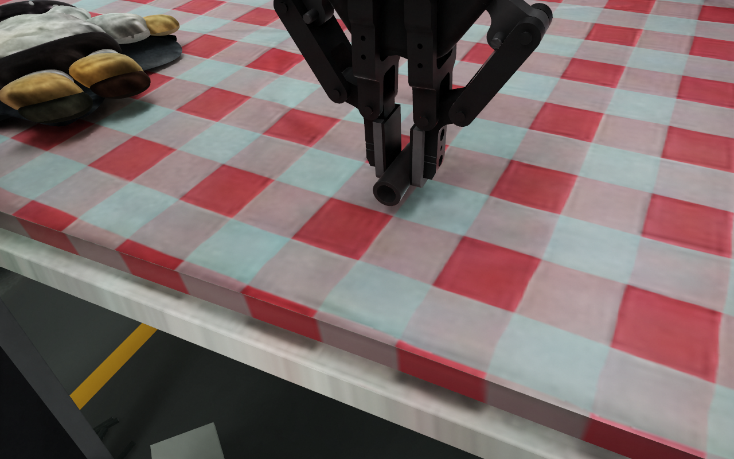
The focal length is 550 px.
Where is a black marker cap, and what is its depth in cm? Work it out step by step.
Pixel: (384, 187)
Edge pixels: (388, 167), (409, 184)
Size in the image = sqrt((409 - 388)^2 + (184 - 167)^2) = 27 px
Real size ≈ 1.5 cm
Depth = focal length * real size / size in the image = 550 * 1.5 / 27 = 30.6 cm
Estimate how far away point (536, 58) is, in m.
0.452
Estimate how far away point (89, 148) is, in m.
0.377
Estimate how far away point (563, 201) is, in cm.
31.0
